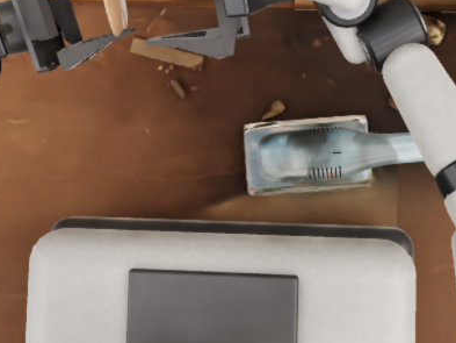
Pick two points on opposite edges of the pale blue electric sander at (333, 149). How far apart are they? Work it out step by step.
Real size ≈ 10.5 cm
Edge pixels: (331, 117), (336, 190)
Apparent size = √((336 - 331)² + (190 - 117)²) = 73 px
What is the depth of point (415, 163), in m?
0.909
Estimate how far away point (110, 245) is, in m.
0.760
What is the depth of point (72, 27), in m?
0.678
